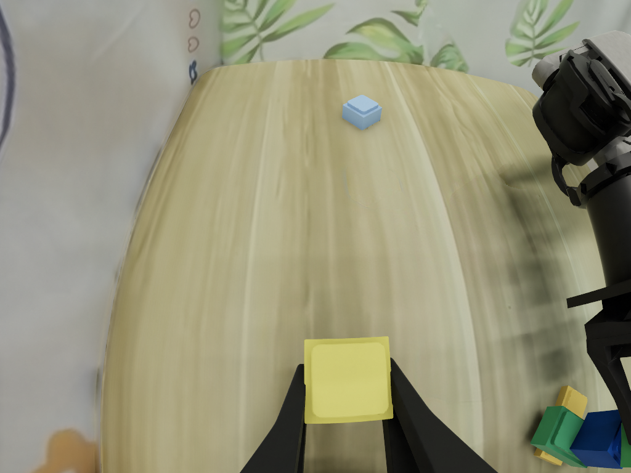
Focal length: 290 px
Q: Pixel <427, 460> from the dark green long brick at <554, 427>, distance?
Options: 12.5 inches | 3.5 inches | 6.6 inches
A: 6.6 inches
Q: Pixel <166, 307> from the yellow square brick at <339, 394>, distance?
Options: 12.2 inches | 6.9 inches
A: 6.9 inches
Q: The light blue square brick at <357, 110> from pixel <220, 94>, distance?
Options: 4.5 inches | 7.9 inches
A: 7.9 inches
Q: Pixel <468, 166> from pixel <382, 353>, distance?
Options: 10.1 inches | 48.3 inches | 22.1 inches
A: 10.1 inches
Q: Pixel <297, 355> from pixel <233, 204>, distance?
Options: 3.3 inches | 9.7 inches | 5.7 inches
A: 5.7 inches
